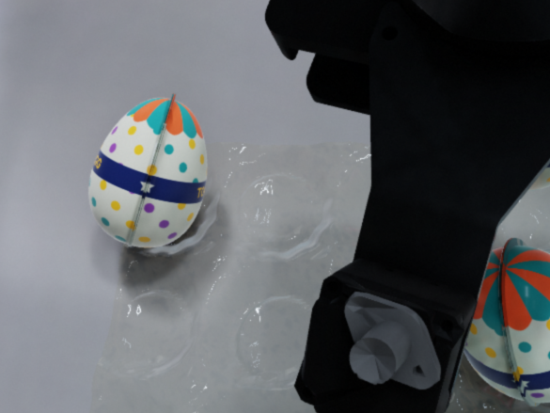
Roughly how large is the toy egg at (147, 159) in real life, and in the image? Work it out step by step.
True size ≈ 6.2 cm
Edge pixels: (147, 99), (147, 247)
Size in the image = 247 − 99 = 148 px
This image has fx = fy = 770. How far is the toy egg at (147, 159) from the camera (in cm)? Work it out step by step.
Depth = focal length × true size / size in the image = 770 × 6.2 / 148 = 32.3 cm
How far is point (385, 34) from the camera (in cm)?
16.6
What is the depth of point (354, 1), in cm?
17.1
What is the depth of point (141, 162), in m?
0.311
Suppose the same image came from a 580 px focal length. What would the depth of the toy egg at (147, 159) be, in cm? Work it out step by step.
Depth = focal length × true size / size in the image = 580 × 6.2 / 148 = 24.3 cm
